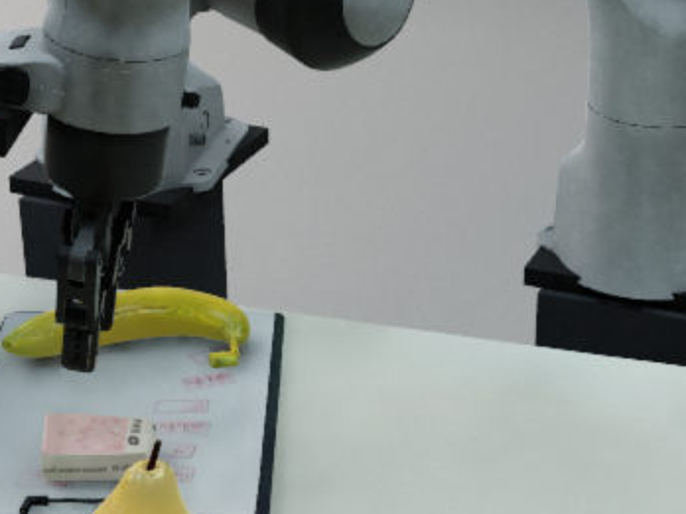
What is the direct line distance between the yellow banana located at [202, 316] and the yellow pear located at [152, 513]? (in m) Round it. Reply in plain English. I'd say 0.3 metres.
What is the direct line distance between the spot at pixel [679, 392] and the spot at pixel [353, 505]? (in m) Round it. Reply in plain English. I'd say 0.3 metres.
What is the direct line distance between the spot at pixel [655, 125] and the pink tissue pack located at [103, 442]? (in m) Round it. Reply in plain English. I'd say 0.5 metres.
What is the direct line distance between the spot at pixel [387, 343] and the spot at pixel [663, 390]? (in m) Round it. Reply in plain English. I'd say 0.2 metres.
What is the direct line distance between the spot at pixel [135, 121] and the spot at pixel [239, 436]? (in m) Round it. Reply in plain English. I'd say 0.3 metres.
i need the depth for the pink tissue pack located at [103, 442]
(in m) Round it. Reply in plain English. Roughly 1.1 metres.
